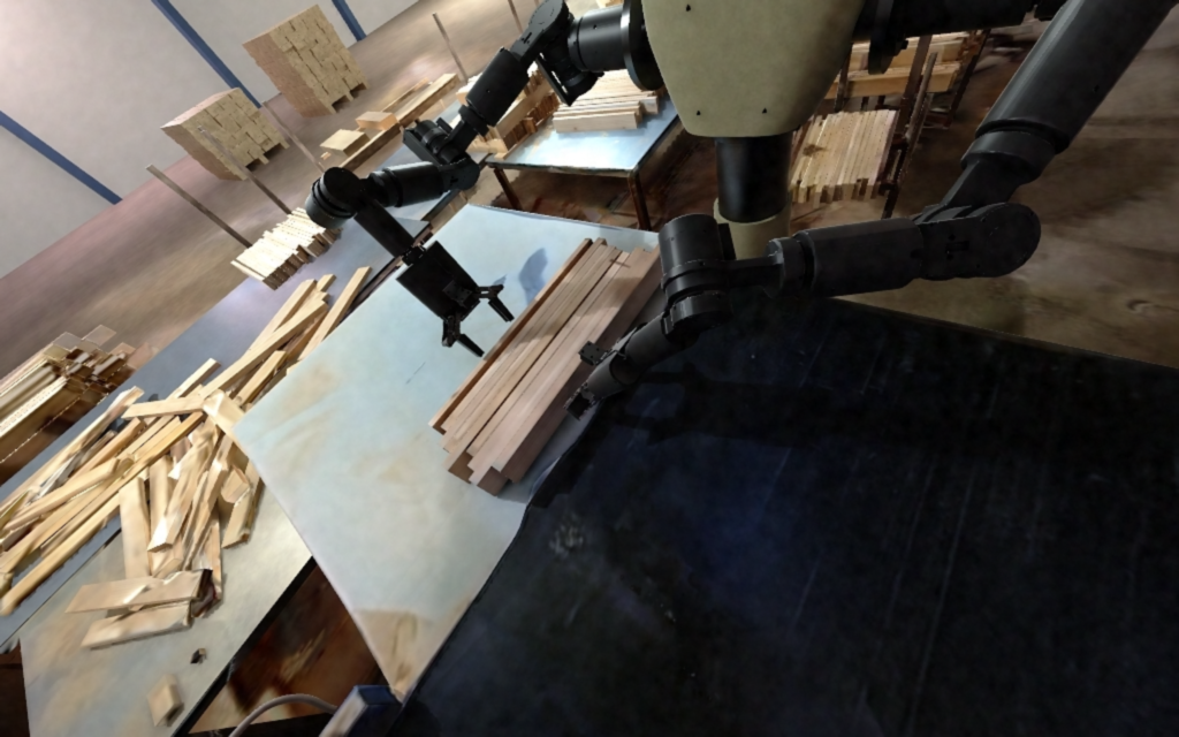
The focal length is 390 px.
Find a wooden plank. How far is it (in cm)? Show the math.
Location: (591, 310)
Edges: (470, 468), (640, 247)
Span in pixels = √((640 − 470)² + (468 − 247)²) = 279 px
True span ≈ 52.0 cm
Depth = focal length × true span / span in pixels = 390 × 52.0 / 279 = 72.7 cm
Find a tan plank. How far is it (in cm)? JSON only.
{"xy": [489, 356], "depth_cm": 73.6}
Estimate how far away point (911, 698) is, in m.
0.39
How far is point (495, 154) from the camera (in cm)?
207.9
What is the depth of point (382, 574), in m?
0.63
